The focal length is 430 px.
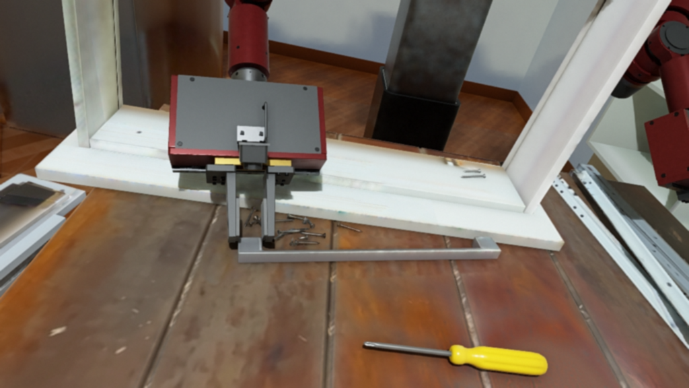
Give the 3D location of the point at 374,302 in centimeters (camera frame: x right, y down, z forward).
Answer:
(2.8, 10.1, 39.6)

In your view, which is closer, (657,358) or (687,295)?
(657,358)

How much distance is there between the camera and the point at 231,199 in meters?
0.40

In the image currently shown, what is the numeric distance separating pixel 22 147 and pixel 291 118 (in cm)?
183.1

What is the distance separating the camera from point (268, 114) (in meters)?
0.42

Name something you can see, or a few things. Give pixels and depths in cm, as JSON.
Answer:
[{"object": "yellow handled screwdriver", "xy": [527, 363], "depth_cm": 35.1}, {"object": "white drawer slide", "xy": [677, 294], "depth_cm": 45.5}, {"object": "grey drawer slide", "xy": [616, 200], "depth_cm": 62.6}, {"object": "silver bar handle", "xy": [246, 246], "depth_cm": 40.4}]

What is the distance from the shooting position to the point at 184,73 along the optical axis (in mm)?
1705

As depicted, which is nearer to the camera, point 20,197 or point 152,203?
point 152,203

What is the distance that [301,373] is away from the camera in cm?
32.6

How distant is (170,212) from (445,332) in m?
0.30

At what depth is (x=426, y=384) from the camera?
33.8 cm

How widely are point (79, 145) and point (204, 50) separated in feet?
4.92

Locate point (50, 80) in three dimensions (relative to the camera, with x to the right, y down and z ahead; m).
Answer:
(-1.158, -0.446, 1.676)

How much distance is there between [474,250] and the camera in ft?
1.52

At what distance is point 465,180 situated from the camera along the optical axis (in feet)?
1.82

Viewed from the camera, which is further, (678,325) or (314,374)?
(678,325)

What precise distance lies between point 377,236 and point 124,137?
0.31 meters

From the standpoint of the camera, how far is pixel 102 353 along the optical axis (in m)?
0.31
